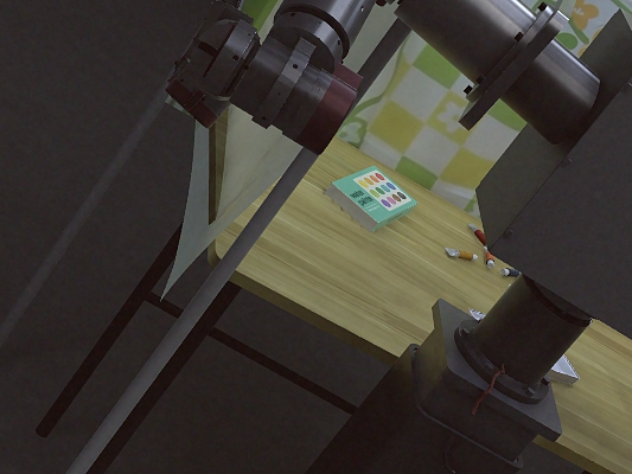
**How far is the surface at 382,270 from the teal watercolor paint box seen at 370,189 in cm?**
roughly 20cm

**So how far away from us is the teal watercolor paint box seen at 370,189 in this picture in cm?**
roughly 240cm

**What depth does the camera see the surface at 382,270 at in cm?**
roughly 224cm

